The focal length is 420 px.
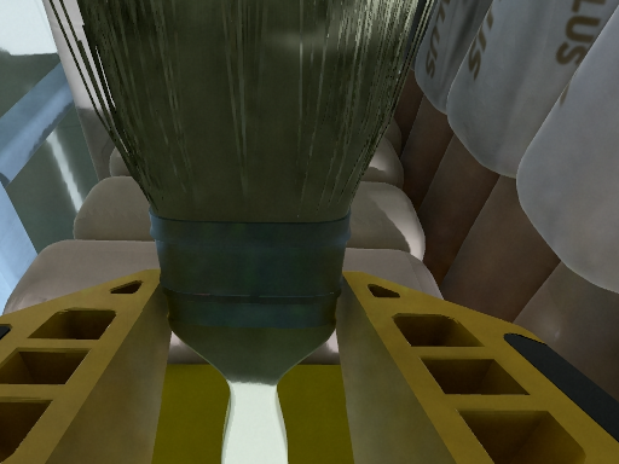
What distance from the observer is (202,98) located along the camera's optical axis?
5.6cm

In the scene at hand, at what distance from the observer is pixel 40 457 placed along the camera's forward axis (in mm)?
43

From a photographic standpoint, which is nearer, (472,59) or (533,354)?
(533,354)

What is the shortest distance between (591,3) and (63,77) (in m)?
0.605

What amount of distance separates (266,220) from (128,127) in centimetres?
2.8

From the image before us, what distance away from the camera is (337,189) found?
7.0 centimetres

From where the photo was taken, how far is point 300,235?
2.96 inches

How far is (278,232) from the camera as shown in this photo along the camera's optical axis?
74 millimetres

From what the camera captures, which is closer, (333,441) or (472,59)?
(333,441)

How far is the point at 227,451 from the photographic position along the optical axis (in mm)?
134

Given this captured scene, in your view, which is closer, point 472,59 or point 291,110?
point 291,110

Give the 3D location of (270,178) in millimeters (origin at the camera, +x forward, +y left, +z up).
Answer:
(67, 7, 9)

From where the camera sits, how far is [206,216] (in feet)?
0.235

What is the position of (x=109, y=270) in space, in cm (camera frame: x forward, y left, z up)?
(32.7, 16.5, -3.1)

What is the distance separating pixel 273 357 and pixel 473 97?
28.3 cm

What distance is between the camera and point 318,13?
0.172 feet

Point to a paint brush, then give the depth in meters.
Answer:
(250, 175), 0.066 meters
